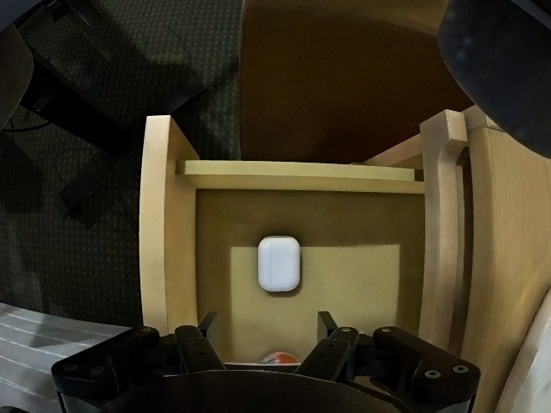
1. the depth at pixel (203, 352) in cm? A rough figure will do.
8 cm
2. Estimate depth: pixel (329, 232). [cm] A rough figure will do.
32 cm
3. What's the depth of pixel (292, 5) in this frame in cm? A rough figure will do.
18 cm
4. Pixel (485, 77) or pixel (145, 37): which one is nearer the camera?
pixel (485, 77)
5. What is the true 3D distance from pixel (329, 232) to pixel (463, 188) in cm? A rough figure will do.
17 cm
